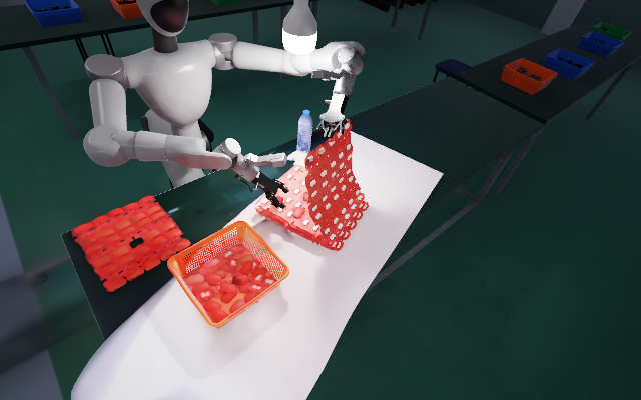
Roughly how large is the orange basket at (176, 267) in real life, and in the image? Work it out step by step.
Actual size ≈ 28.7 cm
Edges: (189, 297), (265, 241)
Size in the image = √((265 − 189)² + (297 − 241)²) = 94 px
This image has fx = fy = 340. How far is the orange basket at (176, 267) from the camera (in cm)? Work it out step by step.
Depth = focal length × actual size / size in the image = 340 × 28.7 / 94 = 103.8 cm
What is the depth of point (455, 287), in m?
2.114
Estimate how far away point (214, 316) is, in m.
1.006
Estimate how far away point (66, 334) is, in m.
1.703
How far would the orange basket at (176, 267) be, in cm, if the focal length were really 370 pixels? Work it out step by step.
Depth = focal length × actual size / size in the image = 370 × 28.7 / 94 = 113.0 cm
